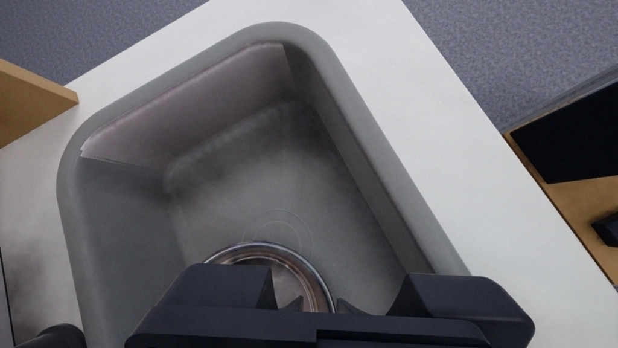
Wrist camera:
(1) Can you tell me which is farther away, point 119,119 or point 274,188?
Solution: I'd go with point 274,188.
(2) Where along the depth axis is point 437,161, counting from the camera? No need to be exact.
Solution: 11 cm from the camera.
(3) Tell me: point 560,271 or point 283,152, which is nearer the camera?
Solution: Point 560,271 is nearer the lens.
